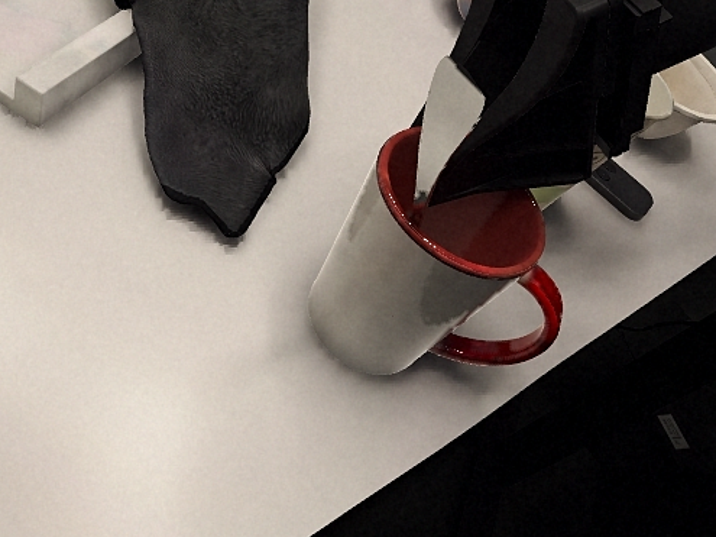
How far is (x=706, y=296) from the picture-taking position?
1.975m

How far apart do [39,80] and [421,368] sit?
257mm

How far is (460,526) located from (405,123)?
0.835 m

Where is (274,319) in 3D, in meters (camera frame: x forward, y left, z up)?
(0.363, 0.045, -0.027)

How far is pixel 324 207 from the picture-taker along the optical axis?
0.428 m

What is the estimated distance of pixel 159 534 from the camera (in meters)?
0.278

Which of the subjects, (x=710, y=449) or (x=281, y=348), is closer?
(x=281, y=348)

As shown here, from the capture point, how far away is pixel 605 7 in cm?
24.1

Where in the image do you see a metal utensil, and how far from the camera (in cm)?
(449, 110), 20.9 cm

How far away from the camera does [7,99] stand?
0.360m

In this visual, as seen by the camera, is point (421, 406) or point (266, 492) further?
point (421, 406)

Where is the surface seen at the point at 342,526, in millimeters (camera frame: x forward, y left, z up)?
(1128, 27, -420)

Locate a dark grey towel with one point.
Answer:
(248,119)

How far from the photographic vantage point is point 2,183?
0.339 metres

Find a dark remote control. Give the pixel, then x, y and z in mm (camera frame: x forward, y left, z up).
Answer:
(614, 187), at (574, -212, 67)

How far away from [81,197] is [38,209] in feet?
0.076

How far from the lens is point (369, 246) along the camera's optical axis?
0.306 metres

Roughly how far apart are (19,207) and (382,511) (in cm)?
97.1

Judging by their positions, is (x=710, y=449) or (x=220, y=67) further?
(x=710, y=449)

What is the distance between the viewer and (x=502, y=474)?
120.0cm
